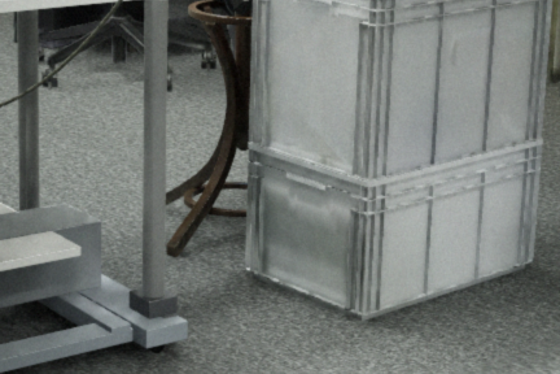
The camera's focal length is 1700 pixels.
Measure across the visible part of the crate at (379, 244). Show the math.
Real size ≈ 70.0 cm
Opposite edges: (246, 232), (535, 227)
Size in pixels = √((535 - 246)² + (232 - 227)²) = 289 px
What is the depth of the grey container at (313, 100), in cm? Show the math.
Real size ≈ 69.9 cm
Opposite edges: (250, 69), (546, 69)
Size in pixels = 546 - 250 = 296 px
Depth = focal length · real size / size in pixels = 1700 · 69.9 / 296 = 401.5 cm
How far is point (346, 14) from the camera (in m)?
3.605
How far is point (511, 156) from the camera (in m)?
3.973
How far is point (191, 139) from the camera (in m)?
5.126
